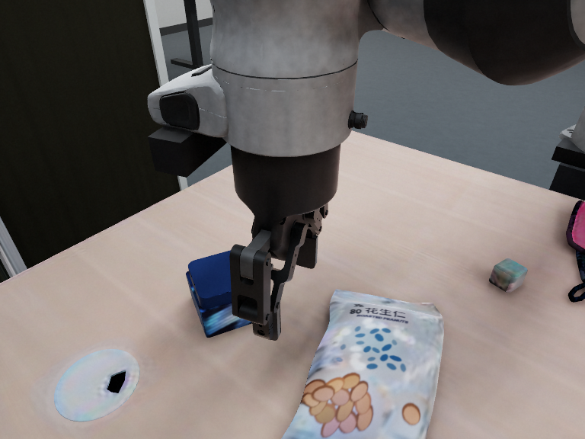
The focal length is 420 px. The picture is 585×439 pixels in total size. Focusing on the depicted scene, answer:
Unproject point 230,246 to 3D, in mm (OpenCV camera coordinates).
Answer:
(-77, 34, 522)

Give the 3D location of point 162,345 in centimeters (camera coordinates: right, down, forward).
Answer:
(-12.4, 12.0, 40.1)

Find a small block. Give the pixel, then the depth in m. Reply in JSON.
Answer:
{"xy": [515, 275], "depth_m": 0.440}

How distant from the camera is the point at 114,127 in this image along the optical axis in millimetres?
1064

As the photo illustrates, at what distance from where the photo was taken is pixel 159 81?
3.689 ft

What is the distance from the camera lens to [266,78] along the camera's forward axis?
0.720 feet

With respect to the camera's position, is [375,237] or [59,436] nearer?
[59,436]

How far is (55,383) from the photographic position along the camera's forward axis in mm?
368

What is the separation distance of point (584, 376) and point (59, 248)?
1.087m

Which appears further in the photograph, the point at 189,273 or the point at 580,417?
the point at 189,273

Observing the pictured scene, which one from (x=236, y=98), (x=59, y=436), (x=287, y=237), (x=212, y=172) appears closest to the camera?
(x=236, y=98)

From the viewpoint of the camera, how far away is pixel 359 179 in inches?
25.80

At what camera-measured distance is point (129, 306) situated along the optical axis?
0.442 m

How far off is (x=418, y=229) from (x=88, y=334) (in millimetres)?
403

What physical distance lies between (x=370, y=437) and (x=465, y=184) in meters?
0.447

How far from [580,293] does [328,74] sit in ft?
1.326

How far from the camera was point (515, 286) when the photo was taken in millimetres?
451

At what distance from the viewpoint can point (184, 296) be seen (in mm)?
452
